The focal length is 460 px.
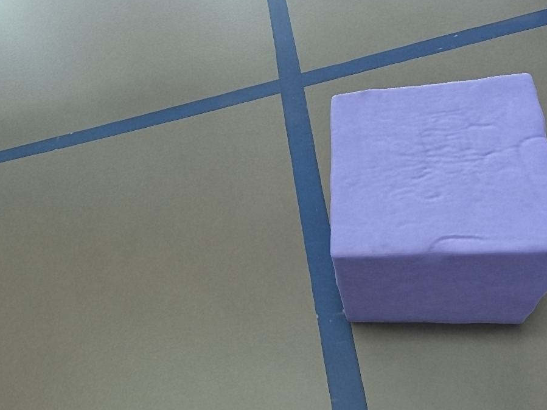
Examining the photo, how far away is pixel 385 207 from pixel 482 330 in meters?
0.070

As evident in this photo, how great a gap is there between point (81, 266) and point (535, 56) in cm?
23.5

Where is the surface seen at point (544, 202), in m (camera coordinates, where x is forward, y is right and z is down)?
(0.123, 0.069, 0.000)

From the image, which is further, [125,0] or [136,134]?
[125,0]

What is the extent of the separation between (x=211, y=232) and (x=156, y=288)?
35mm

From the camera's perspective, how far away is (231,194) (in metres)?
0.220

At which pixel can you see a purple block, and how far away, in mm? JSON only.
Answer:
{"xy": [434, 176], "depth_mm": 133}

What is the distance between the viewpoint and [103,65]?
296mm

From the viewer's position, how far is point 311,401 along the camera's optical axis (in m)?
0.165

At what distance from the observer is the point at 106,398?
0.593 ft

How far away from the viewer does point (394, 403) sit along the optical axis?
6.28 inches

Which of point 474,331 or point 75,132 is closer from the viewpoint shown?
point 474,331

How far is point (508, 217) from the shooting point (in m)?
0.122

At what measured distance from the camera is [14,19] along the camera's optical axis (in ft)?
1.157

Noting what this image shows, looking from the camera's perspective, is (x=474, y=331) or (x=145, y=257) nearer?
(x=474, y=331)

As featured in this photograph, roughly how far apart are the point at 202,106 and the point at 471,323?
0.171 metres

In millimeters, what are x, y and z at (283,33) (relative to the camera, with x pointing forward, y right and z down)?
(272, 5, -99)

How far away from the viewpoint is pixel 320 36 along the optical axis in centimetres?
26.4
